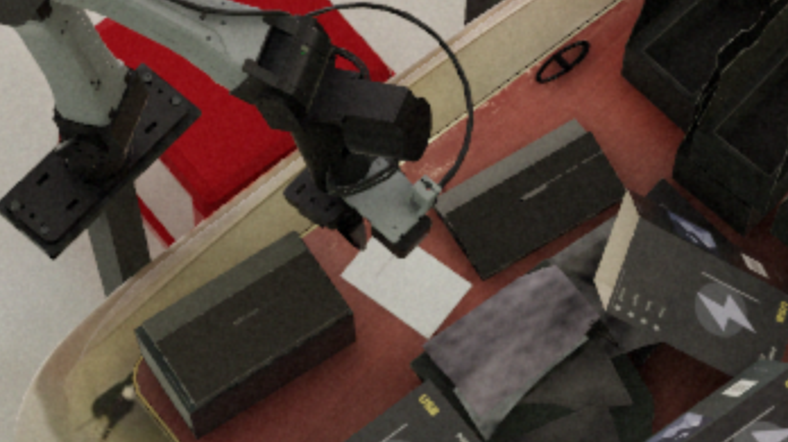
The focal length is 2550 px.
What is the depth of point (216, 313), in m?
2.37
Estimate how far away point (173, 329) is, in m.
2.37
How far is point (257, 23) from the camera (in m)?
2.15
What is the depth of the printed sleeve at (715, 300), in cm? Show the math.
Actual size ≈ 19.0 cm
Edge pixels: (607, 245), (787, 338)
Size in pixels = √((787 − 607)² + (338 − 245)²) = 203 px
Distance from the camera = focal length × actual size ÷ size in pixels = 2550 × 19.0 ÷ 203 = 238.7 cm
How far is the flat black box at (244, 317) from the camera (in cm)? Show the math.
Actual size ≈ 16.8 cm
Edge pixels: (170, 364), (323, 269)
Size in pixels = √((323 − 170)² + (364 − 269)²) = 180 px
Distance from the camera = focal length × actual size ÷ size in pixels = 2550 × 16.8 ÷ 180 = 238.0 cm
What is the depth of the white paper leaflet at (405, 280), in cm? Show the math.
Actual size ≈ 6.8 cm
Edge pixels: (386, 308), (425, 252)
Size in pixels = √((425 − 386)² + (308 − 252)²) = 68 px
Distance from the camera = focal length × actual size ÷ size in pixels = 2550 × 6.8 ÷ 68 = 255.0 cm
